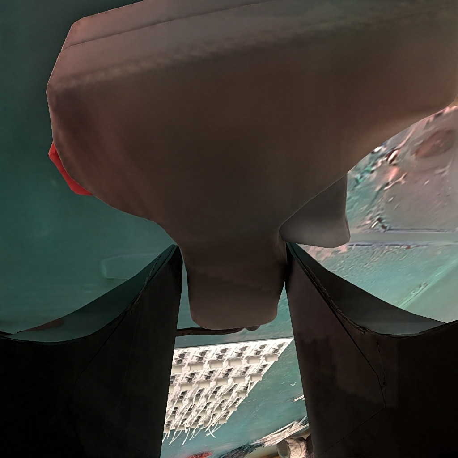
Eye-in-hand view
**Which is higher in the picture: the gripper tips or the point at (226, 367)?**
the gripper tips

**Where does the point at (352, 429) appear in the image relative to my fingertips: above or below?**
below

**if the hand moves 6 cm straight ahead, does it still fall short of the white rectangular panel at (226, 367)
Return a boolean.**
false

